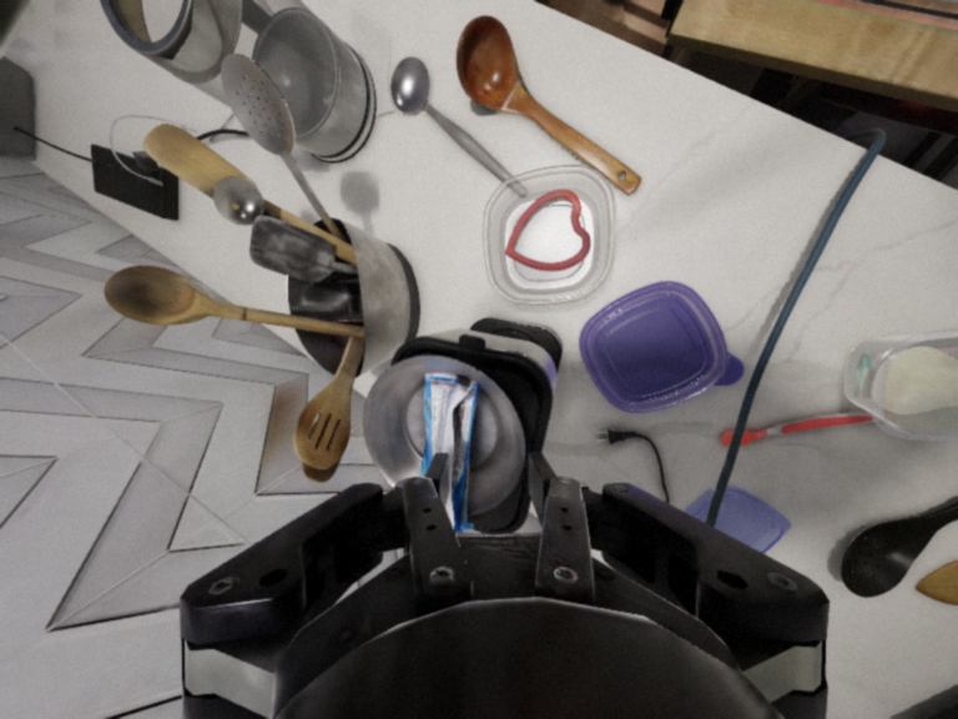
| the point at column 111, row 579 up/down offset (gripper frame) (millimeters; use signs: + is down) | 120 |
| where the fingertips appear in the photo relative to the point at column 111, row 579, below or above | above |
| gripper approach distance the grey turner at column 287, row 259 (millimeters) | 219 |
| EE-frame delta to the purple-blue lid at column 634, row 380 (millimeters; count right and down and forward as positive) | 221, -21, 279 |
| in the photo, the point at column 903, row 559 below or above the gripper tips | below |
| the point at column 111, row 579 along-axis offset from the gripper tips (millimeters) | 77 |
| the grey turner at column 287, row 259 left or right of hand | left |
